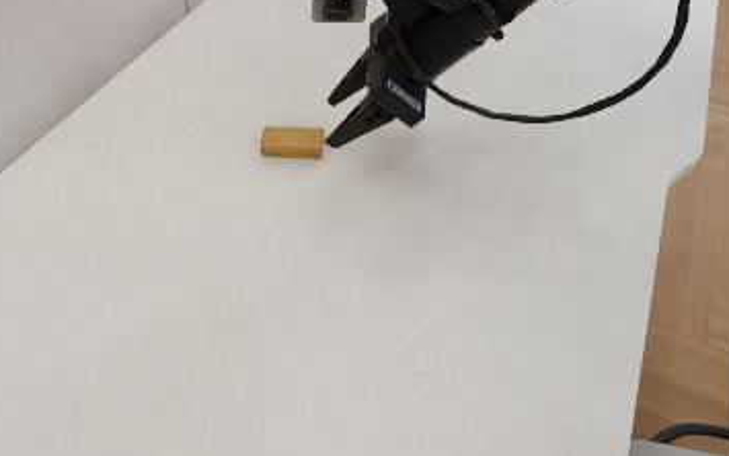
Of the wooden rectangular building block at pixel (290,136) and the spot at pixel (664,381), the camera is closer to the wooden rectangular building block at pixel (290,136).
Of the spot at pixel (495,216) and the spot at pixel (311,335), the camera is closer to the spot at pixel (311,335).
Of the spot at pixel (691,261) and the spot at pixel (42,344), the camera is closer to the spot at pixel (42,344).
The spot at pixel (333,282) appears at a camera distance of 49.9 centimetres.
